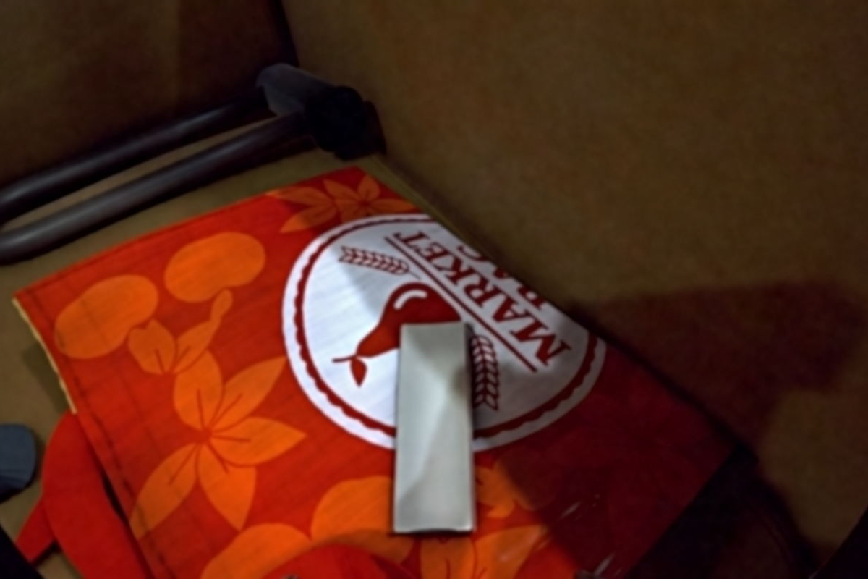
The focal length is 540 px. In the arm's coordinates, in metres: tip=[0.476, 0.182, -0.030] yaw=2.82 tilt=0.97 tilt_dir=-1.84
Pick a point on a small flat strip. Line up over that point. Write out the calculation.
Small flat strip: pixel (426, 365)
Going straight down, the gripper lands: below the image
Error right in the image ≈ -0.009 m
Error up in the image ≈ 0.092 m
Image right, in the arm's axes = (cos(yaw), sin(yaw)) = (cos(2.82), sin(2.82)) = (-0.949, 0.316)
Image up, in the arm's axes = (-sin(yaw), cos(yaw)) = (-0.316, -0.949)
Move = error right × image right + error up × image up = -0.009 × (-0.949, 0.316) + 0.092 × (-0.316, -0.949) = (-0.021, -0.090) m
New position = tip + move = (0.476, 0.182) + (-0.021, -0.090) = (0.455, 0.092) m
Length of the move = √((-0.021)² + (-0.090)²) = 0.092 m
Lined up to begin with (within 0.02 m)? 0.092 ≥ 0.02, so no
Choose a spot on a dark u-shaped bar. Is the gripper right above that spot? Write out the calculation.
Dark u-shaped bar: pixel (314, 101)
Going straight down, the gripper lands: below the image
Error right in the image ≈ -0.084 m
Error up in the image ≈ 0.293 m
Image right, in the arm's axes = (cos(yaw), sin(yaw)) = (cos(2.82), sin(2.82)) = (-0.949, 0.316)
Image up, in the arm's axes = (-sin(yaw), cos(yaw)) = (-0.316, -0.949)
Move = error right × image right + error up × image up = -0.084 × (-0.949, 0.316) + 0.293 × (-0.316, -0.949) = (-0.013, -0.305) m
New position = tip + move = (0.476, 0.182) + (-0.013, -0.305) = (0.463, -0.123) m
Length of the move = √((-0.013)² + (-0.305)²) = 0.305 m
Lined up (within 0.02 m)? 0.305 ≥ 0.02, so no
